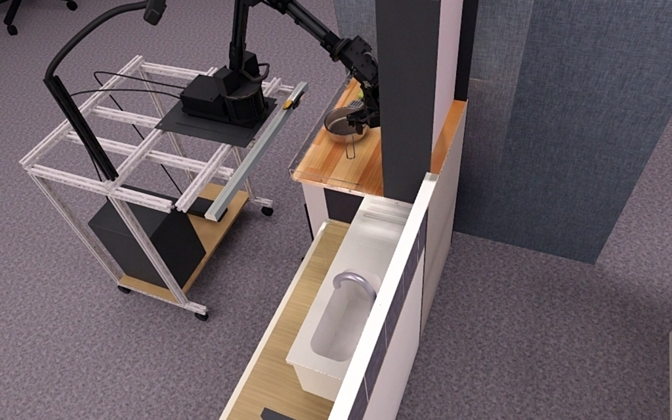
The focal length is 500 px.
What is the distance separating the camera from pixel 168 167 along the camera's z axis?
2.004 meters

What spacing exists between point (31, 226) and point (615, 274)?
2.023 m

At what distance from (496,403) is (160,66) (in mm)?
1301

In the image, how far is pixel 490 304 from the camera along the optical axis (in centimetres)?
146.6

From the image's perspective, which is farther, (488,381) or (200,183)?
(488,381)

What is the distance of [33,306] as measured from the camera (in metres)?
1.627

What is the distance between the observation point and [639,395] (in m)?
1.260

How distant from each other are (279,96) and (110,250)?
109.1 cm

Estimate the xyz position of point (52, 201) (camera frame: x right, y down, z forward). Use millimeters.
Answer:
(-727, -21, 1274)

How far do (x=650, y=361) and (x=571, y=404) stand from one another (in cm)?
25.6

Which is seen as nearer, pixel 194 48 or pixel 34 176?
pixel 34 176

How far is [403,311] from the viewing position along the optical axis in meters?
0.979

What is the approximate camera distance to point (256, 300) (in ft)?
5.107

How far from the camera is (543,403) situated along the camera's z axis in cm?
127.0

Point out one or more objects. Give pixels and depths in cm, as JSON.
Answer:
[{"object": "white cabinet", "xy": [264, 340], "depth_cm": 93.3}]

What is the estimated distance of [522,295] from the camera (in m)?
1.475

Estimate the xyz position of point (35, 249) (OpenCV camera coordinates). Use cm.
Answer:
(-108.3, 14.1, 178.9)

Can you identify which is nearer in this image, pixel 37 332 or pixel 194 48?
pixel 37 332
